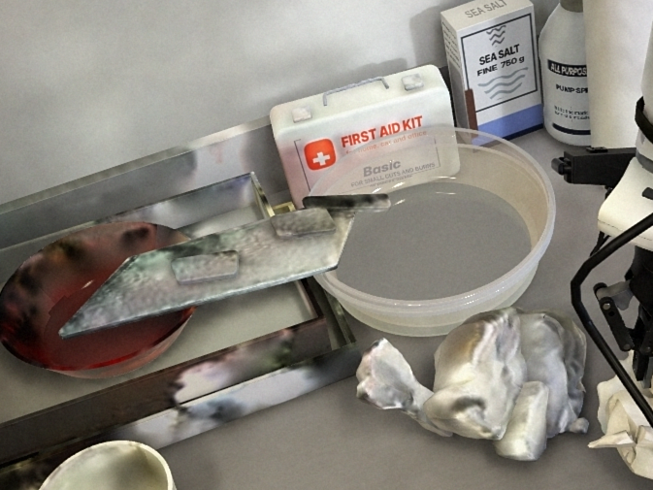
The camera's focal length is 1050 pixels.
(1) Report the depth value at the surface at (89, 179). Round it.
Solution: Its depth is about 1.21m.
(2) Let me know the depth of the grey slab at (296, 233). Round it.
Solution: Depth: 1.06m.
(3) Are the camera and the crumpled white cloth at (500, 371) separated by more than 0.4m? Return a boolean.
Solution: true
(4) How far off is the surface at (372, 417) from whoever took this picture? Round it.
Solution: Roughly 1.00m.
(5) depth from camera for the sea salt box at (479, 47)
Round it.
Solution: About 1.17m from the camera.
